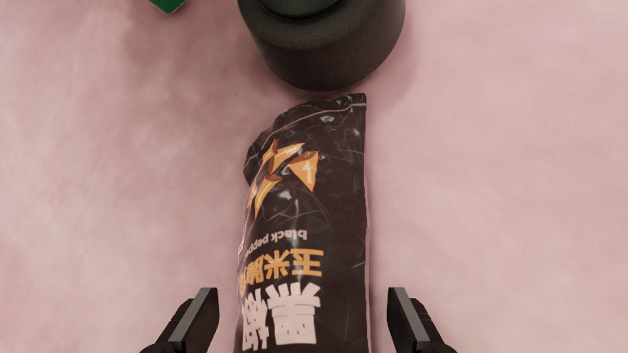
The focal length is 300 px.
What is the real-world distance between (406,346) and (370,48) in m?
0.145

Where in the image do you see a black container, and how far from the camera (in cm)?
(314,48), 15.0 cm

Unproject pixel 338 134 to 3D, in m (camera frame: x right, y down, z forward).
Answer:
(0.015, -0.025, 0.178)

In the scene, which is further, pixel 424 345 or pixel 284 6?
pixel 284 6

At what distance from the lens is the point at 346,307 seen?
15.7 centimetres

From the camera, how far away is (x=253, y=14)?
0.516ft

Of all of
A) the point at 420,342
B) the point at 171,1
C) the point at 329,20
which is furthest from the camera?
the point at 171,1

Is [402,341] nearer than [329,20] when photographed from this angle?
Yes

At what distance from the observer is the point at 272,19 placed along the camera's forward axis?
0.503 feet

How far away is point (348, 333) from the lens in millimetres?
155

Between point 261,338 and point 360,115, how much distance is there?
13.9cm

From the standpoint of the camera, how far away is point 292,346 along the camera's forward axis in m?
0.150

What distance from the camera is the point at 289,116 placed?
18.9cm

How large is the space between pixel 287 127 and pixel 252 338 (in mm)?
122

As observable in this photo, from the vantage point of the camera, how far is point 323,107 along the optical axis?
185mm

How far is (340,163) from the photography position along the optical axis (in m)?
0.171

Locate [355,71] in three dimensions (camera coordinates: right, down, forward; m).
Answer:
(0.024, -0.061, 0.173)

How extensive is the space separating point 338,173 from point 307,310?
0.240ft
